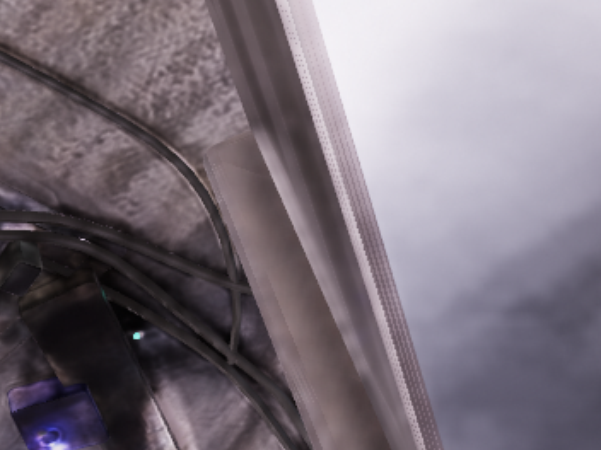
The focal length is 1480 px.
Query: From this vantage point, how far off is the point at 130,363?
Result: In this image, the depth of the point at 130,363 is roughly 1147 millimetres.
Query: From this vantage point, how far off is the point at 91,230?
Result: The range from the camera to the point at 91,230 is 1063 millimetres.
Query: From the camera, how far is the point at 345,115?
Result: In camera coordinates, the point at 345,115 has a depth of 65 millimetres.
